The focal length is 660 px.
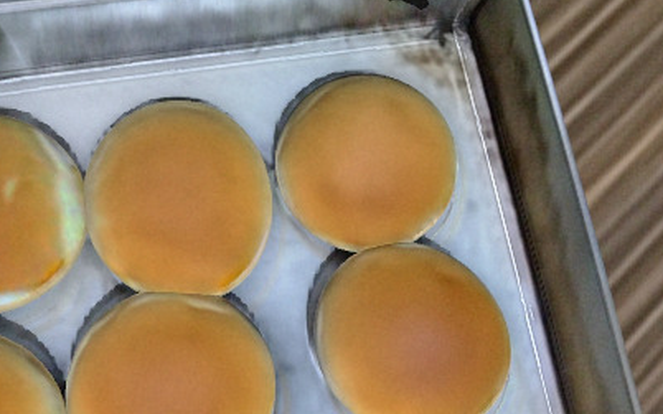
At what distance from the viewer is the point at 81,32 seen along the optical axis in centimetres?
35.9

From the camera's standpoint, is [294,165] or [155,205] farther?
[294,165]

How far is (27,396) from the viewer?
318 mm

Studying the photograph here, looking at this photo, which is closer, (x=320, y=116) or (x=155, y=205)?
(x=155, y=205)

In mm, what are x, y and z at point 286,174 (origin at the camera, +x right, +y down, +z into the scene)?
(-26, -19, 376)

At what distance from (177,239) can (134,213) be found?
27 mm

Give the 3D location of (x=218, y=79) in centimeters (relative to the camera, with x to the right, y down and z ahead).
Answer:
(-6.9, -7.8, 40.7)

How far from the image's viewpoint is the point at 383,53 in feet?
1.404

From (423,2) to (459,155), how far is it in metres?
0.096

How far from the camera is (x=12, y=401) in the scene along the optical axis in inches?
12.34

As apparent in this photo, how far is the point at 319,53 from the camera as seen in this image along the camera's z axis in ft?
1.383

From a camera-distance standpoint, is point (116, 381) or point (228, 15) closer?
point (116, 381)

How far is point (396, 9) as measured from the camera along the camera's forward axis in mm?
407

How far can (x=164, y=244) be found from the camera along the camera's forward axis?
13.50 inches

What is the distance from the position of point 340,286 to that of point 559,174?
135 millimetres

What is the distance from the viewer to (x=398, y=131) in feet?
1.242

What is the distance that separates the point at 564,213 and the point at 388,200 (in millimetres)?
97

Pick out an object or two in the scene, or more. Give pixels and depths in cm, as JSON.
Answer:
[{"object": "golden bun", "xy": [362, 129], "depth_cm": 37.6}]
